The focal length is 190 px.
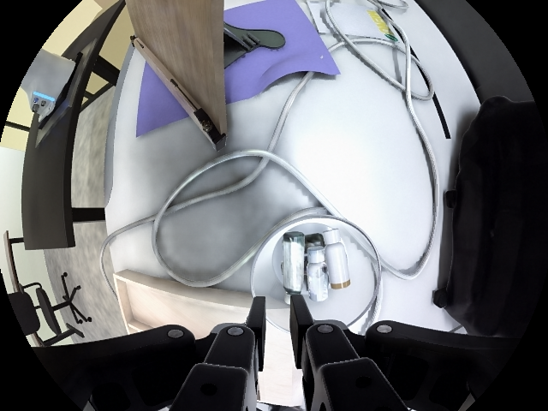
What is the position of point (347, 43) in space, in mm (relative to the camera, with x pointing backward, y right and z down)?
(-211, 113, -251)

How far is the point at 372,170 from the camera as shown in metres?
0.219

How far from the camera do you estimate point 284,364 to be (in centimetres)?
18.8

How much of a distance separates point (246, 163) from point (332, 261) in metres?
0.152

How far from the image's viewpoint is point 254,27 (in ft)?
0.769

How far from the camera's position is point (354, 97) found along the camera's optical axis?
22.1 cm

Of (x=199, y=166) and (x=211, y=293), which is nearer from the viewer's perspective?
(x=211, y=293)

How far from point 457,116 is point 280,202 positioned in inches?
13.61

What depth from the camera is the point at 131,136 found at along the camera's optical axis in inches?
10.08

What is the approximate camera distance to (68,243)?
226 mm

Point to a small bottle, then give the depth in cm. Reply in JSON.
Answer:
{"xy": [340, 259], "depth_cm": 17.9}

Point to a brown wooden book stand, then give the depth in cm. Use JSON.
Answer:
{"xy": [204, 52], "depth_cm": 11.3}

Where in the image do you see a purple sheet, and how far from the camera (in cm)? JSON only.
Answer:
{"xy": [282, 60], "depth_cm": 22.7}

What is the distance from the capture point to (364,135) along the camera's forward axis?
0.220m

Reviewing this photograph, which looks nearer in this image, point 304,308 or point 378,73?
point 304,308

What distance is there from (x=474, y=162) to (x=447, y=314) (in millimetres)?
252

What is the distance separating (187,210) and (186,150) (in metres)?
0.083

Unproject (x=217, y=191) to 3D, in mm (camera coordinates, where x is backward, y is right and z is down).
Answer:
(-230, -70, -17)

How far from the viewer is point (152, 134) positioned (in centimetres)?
25.1
